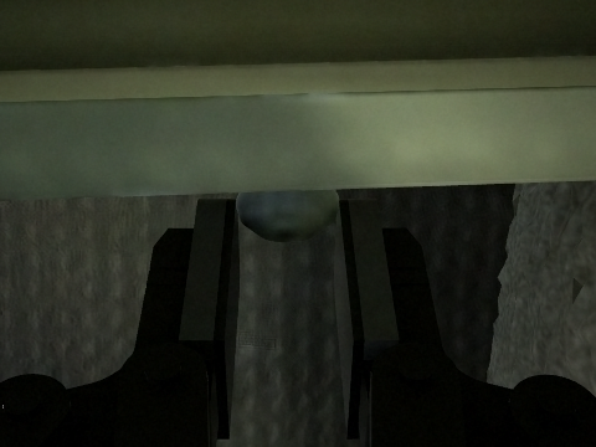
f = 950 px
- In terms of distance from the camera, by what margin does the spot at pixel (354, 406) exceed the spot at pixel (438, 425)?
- 2.2 centimeters
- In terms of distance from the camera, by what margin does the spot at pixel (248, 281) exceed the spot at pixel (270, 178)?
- 54.8 centimeters
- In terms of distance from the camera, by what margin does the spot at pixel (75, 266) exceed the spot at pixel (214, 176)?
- 53.6 centimeters
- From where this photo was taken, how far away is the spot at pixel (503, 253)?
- 68.2 centimeters
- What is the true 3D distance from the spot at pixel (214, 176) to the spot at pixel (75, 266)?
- 55.6 centimeters
